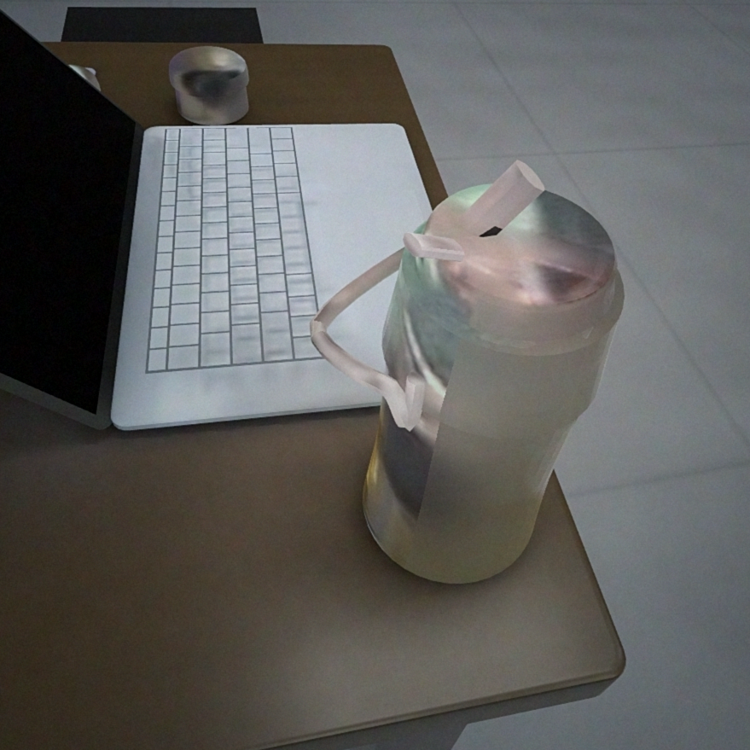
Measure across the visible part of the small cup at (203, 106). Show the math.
Physical size ≈ 6.4 cm
Endpoints: (177, 107), (248, 105)
Size in the image = √((248 − 177)² + (107 − 105)²) = 71 px
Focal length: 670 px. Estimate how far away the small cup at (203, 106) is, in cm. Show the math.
Depth = focal length × physical size ÷ size in the image = 670 × 6.4 ÷ 71 = 60.4 cm
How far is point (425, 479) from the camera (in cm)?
30.3
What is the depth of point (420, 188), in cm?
57.7
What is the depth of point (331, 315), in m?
0.294
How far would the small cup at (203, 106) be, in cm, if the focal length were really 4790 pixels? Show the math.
Depth = focal length × physical size ÷ size in the image = 4790 × 6.4 ÷ 71 = 431.8 cm
